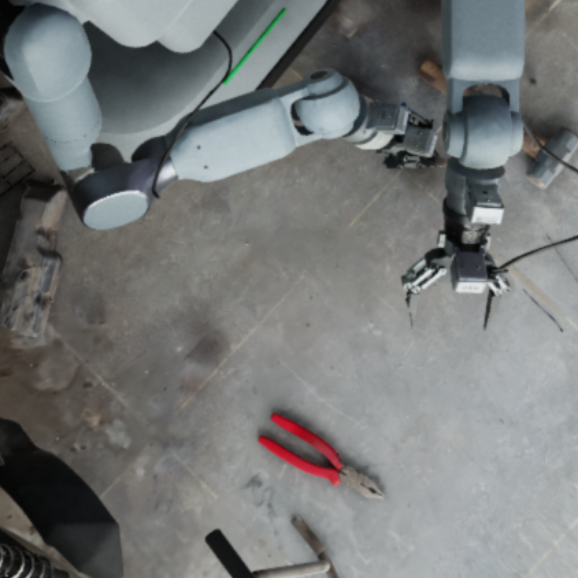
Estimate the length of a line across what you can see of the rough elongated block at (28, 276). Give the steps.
Physical span ~ 28.0 cm
Edge pixels: (15, 331), (53, 179)
Span in pixels = sqrt((53 - 15)**2 + (331 - 179)**2) = 157 px
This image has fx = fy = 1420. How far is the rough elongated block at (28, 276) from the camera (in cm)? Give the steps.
Depth = focal length * physical span / span in pixels = 1420 * 28.0 / 157 = 253.2 cm
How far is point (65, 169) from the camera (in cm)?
204.2
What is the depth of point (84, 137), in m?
1.955
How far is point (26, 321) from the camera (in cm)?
245.8
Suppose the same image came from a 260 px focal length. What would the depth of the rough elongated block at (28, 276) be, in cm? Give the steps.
Depth = focal length * physical span / span in pixels = 260 * 28.0 / 157 = 46.4 cm
